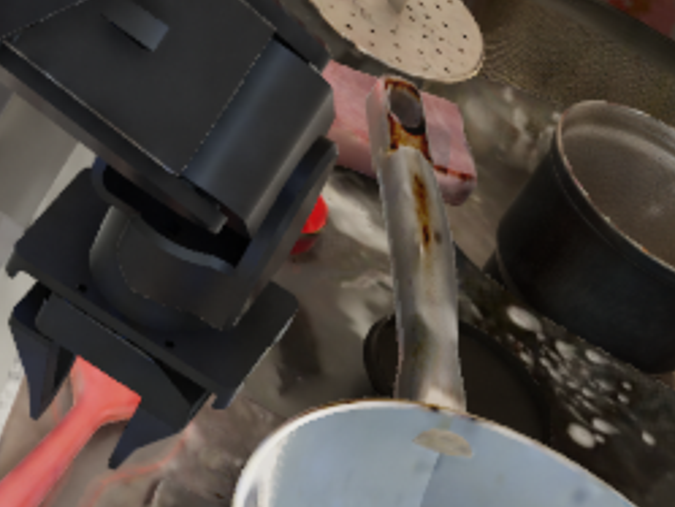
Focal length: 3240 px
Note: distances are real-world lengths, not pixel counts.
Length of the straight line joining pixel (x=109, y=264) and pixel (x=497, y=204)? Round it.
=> about 0.7m
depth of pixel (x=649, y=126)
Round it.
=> about 1.8m
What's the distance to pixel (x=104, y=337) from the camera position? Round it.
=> about 1.3m
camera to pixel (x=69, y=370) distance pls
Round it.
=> about 1.3m
